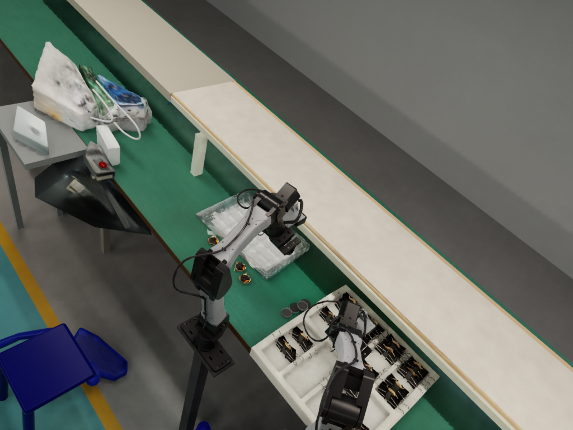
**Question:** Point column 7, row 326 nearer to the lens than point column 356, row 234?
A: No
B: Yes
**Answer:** A

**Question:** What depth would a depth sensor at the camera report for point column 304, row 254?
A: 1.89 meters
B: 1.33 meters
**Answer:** A

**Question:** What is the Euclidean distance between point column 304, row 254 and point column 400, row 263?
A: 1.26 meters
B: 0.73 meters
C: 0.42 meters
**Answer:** C

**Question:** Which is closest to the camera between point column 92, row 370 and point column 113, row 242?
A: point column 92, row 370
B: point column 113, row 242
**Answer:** A

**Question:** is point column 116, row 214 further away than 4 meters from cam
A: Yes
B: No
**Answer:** B

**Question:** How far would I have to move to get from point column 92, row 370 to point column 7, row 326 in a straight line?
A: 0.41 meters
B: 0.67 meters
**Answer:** B

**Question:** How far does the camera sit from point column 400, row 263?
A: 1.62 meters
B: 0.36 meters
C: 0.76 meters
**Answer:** A

